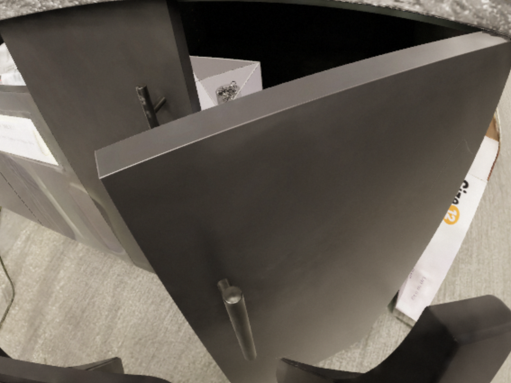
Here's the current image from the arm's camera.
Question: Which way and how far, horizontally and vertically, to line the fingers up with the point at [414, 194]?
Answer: Move 18.2 cm to the right and 2.9 cm up to align with the point at [414, 194].

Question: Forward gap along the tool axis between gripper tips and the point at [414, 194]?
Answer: Around 13.7 cm to go.

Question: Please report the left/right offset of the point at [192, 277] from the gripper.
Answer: Roughly 0.6 cm to the left for the point at [192, 277].

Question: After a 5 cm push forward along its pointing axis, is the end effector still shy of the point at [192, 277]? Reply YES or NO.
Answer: YES

